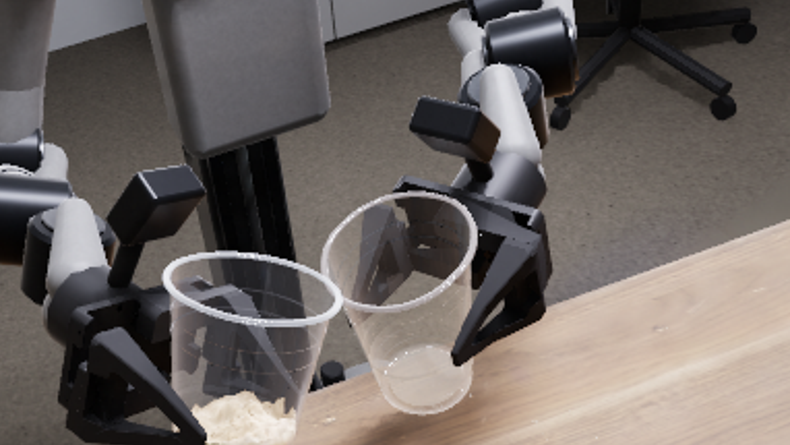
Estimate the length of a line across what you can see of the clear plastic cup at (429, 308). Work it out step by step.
Physical size ~ 13.6 cm
Edge pixels: (374, 201), (469, 387)
Size in the image = sqrt((469 - 374)**2 + (387 - 201)**2) = 209 px
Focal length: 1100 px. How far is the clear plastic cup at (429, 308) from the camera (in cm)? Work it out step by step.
Depth = focal length * physical size / size in the image = 1100 * 13.6 / 209 = 71.6 cm
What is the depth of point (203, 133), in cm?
115.9
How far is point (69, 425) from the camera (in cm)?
61.6
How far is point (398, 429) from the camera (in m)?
0.844
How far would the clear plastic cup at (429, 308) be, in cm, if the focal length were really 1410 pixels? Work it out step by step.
Depth = focal length * physical size / size in the image = 1410 * 13.6 / 209 = 91.8 cm
